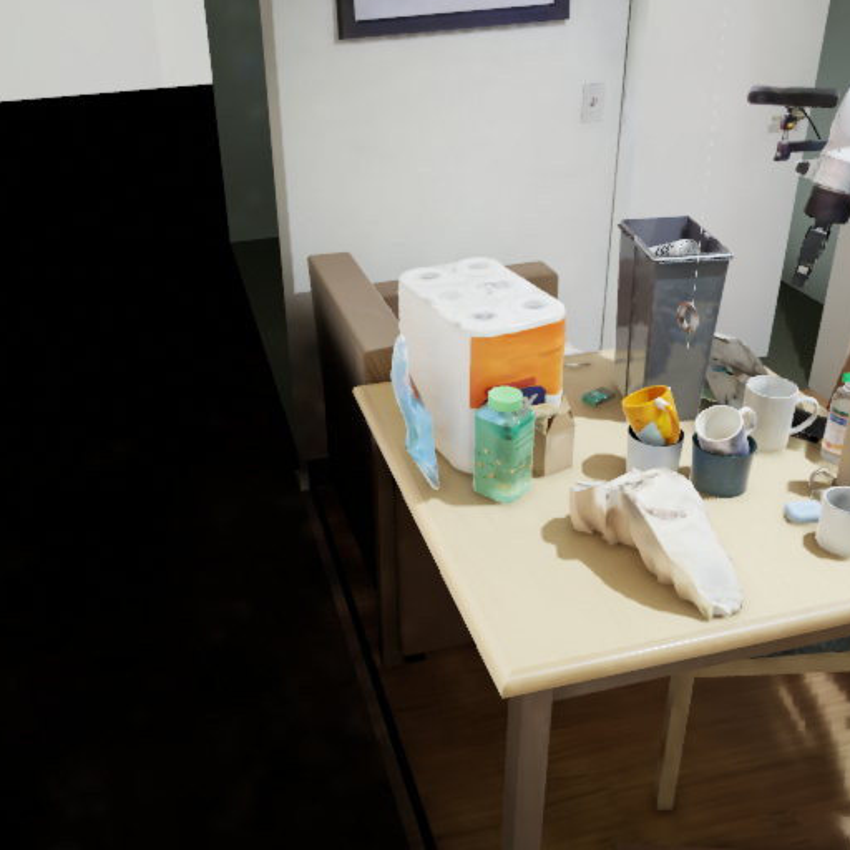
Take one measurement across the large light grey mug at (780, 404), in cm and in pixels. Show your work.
Actual span ≈ 13.5 cm
Edges: (780, 377), (780, 449)
Span in the image = 449 − 377 = 72 px
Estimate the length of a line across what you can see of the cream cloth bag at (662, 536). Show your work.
Actual span ≈ 13.8 cm
Edges: (644, 564), (693, 490)
Span in the image = √((693 − 644)² + (564 − 490)²) = 89 px
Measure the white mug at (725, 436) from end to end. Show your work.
Actual span ≈ 9.1 cm
Edges: (725, 405), (725, 456)
Span in the image = 456 − 405 = 51 px
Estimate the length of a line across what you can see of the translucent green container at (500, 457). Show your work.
Actual span ≈ 10.2 cm
Edges: (473, 451), (532, 454)
Span in the image = √((532 − 473)² + (454 − 451)²) = 59 px
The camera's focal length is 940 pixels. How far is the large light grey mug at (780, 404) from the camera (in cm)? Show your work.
Depth = focal length × actual span ÷ span in the image = 940 × 13.5 ÷ 72 = 176.2 cm
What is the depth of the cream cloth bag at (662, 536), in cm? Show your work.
Depth = focal length × actual span ÷ span in the image = 940 × 13.8 ÷ 89 = 145.8 cm
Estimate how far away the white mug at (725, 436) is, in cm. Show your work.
Depth = focal length × actual span ÷ span in the image = 940 × 9.1 ÷ 51 = 167.7 cm
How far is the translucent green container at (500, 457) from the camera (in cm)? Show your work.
Depth = focal length × actual span ÷ span in the image = 940 × 10.2 ÷ 59 = 162.5 cm
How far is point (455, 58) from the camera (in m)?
2.557
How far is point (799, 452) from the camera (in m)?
1.748
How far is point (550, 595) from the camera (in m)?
1.431
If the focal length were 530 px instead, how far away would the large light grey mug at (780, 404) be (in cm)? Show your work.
Depth = focal length × actual span ÷ span in the image = 530 × 13.5 ÷ 72 = 99.4 cm
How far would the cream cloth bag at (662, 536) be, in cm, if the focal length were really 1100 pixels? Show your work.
Depth = focal length × actual span ÷ span in the image = 1100 × 13.8 ÷ 89 = 170.6 cm
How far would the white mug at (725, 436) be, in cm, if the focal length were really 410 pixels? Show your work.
Depth = focal length × actual span ÷ span in the image = 410 × 9.1 ÷ 51 = 73.2 cm
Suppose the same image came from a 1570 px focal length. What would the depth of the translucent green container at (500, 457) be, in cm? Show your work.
Depth = focal length × actual span ÷ span in the image = 1570 × 10.2 ÷ 59 = 271.4 cm
